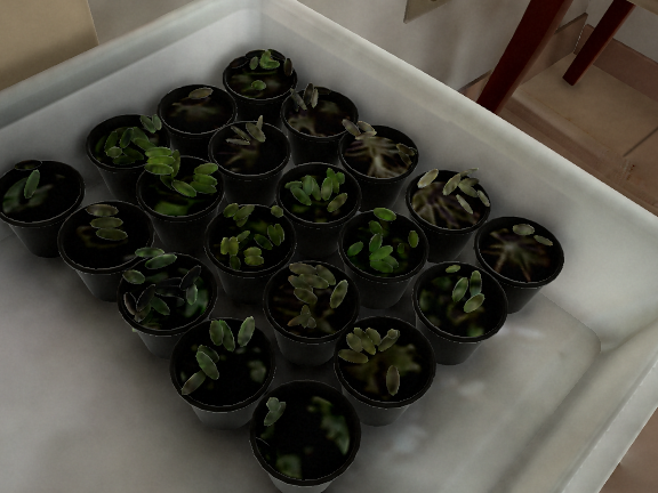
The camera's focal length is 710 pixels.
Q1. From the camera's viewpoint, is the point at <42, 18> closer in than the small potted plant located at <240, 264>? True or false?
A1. False

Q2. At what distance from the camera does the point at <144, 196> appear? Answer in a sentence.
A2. Relative to the camera, the point at <144, 196> sits at a depth of 459 mm.

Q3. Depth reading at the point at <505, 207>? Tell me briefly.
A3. The scene depth at the point at <505, 207> is 481 mm.

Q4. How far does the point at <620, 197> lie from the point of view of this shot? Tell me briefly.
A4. The point at <620, 197> is at a depth of 432 mm.

